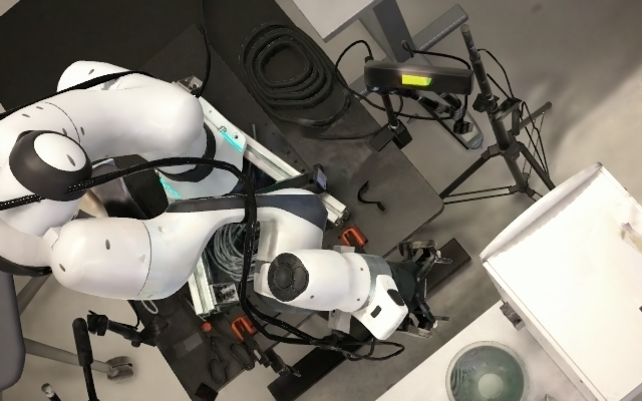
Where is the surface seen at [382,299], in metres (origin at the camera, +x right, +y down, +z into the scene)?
(0.089, 0.143, 1.447)

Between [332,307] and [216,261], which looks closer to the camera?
[332,307]

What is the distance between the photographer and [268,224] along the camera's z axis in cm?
147.6

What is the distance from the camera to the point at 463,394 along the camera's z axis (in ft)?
6.632

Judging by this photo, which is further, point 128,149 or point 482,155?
point 482,155

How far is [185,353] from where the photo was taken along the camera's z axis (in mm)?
1892

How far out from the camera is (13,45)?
7.222 feet

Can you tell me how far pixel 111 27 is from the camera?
214.3cm

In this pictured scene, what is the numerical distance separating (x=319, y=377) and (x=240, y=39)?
908mm

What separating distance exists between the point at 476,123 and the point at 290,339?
3.937ft

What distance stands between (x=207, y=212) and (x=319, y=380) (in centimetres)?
121.5

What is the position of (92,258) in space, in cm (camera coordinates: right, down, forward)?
(-29.0, 7.3, 126.8)

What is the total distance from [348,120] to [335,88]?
0.244 feet

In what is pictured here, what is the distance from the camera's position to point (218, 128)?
1.877 meters

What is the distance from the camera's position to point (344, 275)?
4.634ft

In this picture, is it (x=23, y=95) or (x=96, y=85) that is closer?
(x=96, y=85)

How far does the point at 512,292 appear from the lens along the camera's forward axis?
1630 mm
